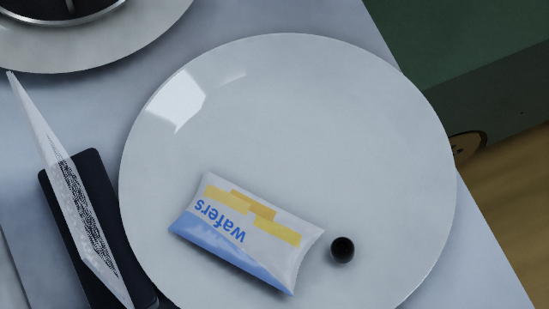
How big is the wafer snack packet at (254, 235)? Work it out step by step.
Actual size ≈ 10.4 cm
Opposite edges: (190, 203), (301, 259)
Size in pixels = √((301 − 190)² + (259 − 203)²) = 124 px
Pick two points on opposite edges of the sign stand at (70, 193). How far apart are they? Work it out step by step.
Actual size ≈ 5.4 cm
Opposite edges: (48, 203), (109, 178)
Size in pixels = √((109 − 48)² + (203 − 178)²) = 66 px
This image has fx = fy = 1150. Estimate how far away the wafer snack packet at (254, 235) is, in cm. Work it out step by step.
Distance = focal length × actual size / size in pixels = 1150 × 10.4 / 124 = 96.5 cm
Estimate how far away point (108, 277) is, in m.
0.809
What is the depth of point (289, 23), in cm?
103.4
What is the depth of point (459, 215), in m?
0.953
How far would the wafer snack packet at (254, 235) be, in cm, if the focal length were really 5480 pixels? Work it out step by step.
Distance = focal length × actual size / size in pixels = 5480 × 10.4 / 124 = 459.6 cm
